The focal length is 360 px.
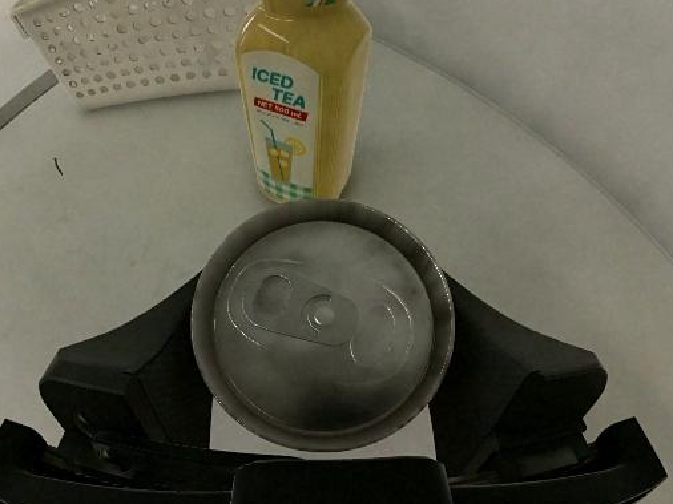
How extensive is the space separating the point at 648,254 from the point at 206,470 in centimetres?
39.7

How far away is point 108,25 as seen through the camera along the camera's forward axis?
0.679 ft

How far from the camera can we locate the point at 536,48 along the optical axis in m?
0.25

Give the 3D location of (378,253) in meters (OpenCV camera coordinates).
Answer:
(0.010, 0.000, 0.081)

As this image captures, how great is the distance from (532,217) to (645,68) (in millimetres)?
164

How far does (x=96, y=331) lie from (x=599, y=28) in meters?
0.44

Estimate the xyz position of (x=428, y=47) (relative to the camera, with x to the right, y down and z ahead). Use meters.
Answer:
(0.098, -0.212, 0.324)

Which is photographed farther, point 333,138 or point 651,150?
point 651,150

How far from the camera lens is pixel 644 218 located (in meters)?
0.27

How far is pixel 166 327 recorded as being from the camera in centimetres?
6.9

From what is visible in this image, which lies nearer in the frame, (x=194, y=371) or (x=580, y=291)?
(x=194, y=371)

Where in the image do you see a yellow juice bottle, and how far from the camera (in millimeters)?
[299,72], 144 millimeters

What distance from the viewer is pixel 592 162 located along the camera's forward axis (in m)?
0.28

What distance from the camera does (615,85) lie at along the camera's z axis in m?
0.21

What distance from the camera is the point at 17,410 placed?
0.17m

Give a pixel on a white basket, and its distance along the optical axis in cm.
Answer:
[150,36], 22.8 cm

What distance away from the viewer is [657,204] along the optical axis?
0.25 metres

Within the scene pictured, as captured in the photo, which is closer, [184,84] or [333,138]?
[333,138]

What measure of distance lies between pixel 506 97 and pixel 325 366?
0.34 metres
